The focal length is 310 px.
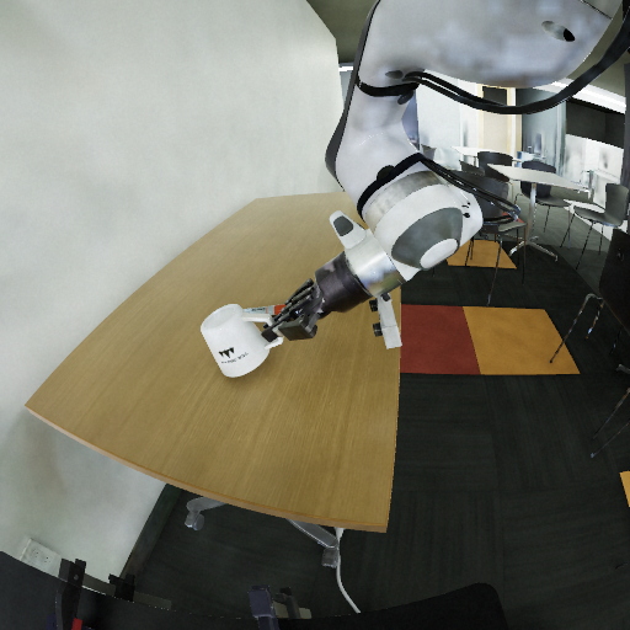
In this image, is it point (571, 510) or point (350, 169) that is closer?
point (350, 169)

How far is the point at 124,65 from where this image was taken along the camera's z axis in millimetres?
624

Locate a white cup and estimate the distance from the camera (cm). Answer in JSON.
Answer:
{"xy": [234, 356], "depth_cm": 46.6}

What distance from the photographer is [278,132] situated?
1.907 m

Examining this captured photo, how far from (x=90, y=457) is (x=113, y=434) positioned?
43.6cm

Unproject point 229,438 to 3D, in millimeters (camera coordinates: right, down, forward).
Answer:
(-119, 172, 400)

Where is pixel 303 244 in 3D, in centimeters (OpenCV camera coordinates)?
(-3.6, -21.9, 95.0)

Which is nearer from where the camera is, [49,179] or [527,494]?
[49,179]

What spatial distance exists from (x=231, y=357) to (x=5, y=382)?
1.821ft

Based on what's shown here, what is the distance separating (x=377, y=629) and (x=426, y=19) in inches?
16.01

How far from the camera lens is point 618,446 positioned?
82.8 cm

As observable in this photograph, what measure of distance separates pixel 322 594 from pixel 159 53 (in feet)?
6.207

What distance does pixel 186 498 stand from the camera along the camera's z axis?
3.287ft

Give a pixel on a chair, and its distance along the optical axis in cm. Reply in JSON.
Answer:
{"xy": [613, 273], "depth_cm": 86.5}

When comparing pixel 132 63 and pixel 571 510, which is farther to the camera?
pixel 571 510

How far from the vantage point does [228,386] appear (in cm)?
48.4

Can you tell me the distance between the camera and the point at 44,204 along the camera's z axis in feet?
1.679

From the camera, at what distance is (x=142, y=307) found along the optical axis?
2.472 feet

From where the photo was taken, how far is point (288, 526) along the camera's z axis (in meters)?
0.905
